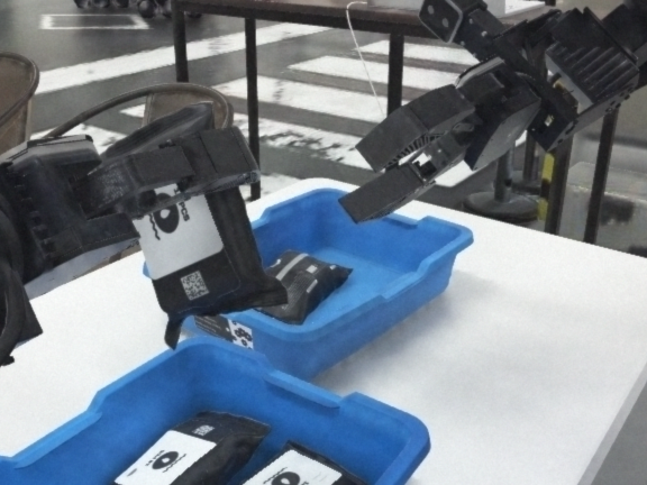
Distance of the spot at pixel (x=446, y=310) from the lens?
~33.9in
Distance between the spot at pixel (x=446, y=310) and the spot at pixel (x=470, y=444) please
~9.2in
Based on this photo, what's the distance between the spot at pixel (x=540, y=418) and the spot at pixel (x=447, y=91)?
~12.6in
Is the spot at pixel (x=377, y=27) nearer than 44in to the camera or not?
no
